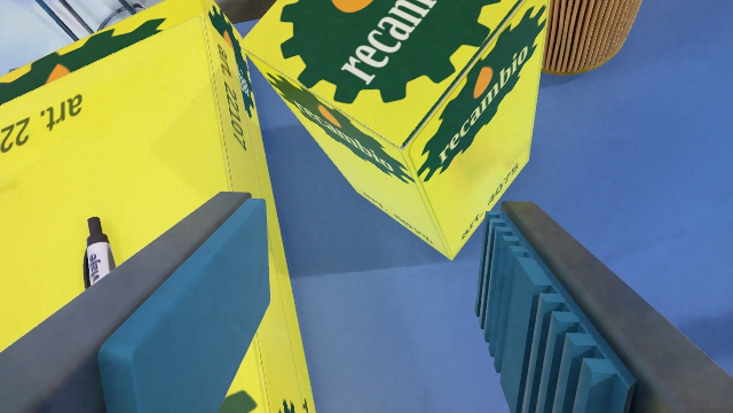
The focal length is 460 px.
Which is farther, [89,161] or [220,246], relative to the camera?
[89,161]

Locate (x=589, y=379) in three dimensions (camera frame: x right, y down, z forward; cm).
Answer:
(1.9, 1.5, 4.0)

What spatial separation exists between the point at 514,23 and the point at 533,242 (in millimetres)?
95

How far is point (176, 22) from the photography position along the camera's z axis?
0.30 meters

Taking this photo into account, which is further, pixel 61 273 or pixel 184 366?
pixel 61 273

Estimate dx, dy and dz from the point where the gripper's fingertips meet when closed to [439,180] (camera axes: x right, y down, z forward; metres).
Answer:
(0.025, -0.018, 0.077)

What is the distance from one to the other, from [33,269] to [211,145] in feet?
0.34

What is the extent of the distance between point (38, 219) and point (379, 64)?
0.641ft

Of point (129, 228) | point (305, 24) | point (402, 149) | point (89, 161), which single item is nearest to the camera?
point (402, 149)

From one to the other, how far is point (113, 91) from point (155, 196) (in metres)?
0.07

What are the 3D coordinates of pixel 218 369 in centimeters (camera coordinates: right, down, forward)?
(-2.0, 2.2, 6.1)

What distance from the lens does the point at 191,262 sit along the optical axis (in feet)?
0.18

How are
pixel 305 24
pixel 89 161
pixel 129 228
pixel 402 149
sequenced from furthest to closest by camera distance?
pixel 89 161, pixel 129 228, pixel 305 24, pixel 402 149

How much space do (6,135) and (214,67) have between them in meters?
0.13

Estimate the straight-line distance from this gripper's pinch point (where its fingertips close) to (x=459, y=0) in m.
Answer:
0.09

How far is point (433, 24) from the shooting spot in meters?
0.14

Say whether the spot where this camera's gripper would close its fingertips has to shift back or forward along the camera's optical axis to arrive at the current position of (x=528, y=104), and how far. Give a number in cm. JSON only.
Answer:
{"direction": "forward", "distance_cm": 11.0}

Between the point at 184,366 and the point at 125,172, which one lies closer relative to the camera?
the point at 184,366

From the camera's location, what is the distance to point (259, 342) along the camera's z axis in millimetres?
178

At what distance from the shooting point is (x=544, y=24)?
0.16m

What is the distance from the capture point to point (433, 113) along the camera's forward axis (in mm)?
128

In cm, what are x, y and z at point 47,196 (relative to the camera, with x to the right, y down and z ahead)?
(-16.0, -0.5, 23.1)

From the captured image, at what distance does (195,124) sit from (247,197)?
0.16 meters

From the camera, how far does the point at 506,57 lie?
0.15m

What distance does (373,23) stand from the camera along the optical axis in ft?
0.47

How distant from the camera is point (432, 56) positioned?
0.13 metres

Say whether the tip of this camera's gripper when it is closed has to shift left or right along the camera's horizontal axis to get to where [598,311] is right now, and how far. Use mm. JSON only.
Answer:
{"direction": "right", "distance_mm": 22}
